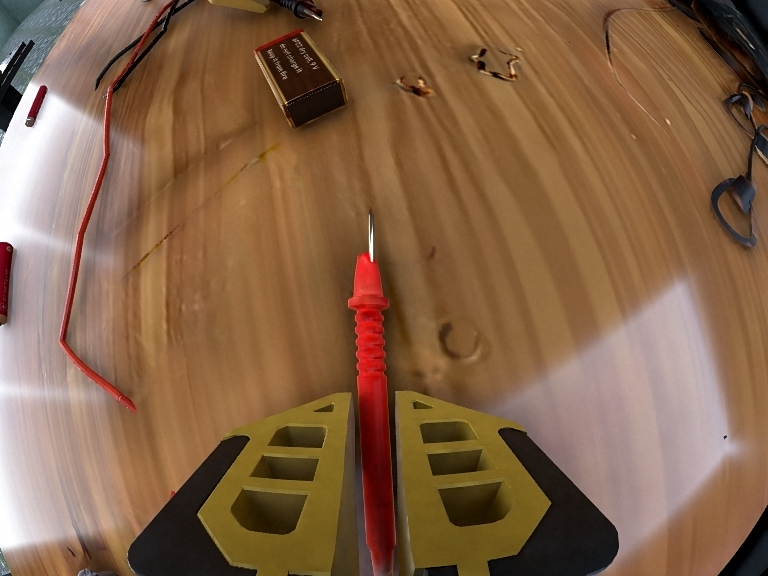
alignment move for the black probe cable at (172, 10)?
[A] left by 0.143 meters / down by 0.180 meters [B] left by 0.143 meters / up by 0.180 meters [C] right by 0.143 meters / up by 0.180 meters [D] right by 0.143 meters / down by 0.180 meters
-> B
Along the gripper's axis, how far is the black probe cable at (172, 10) ahead of the jaws?
[A] 0.224 meters [B] 0.158 meters [C] 0.111 meters [D] 0.318 meters
-> B
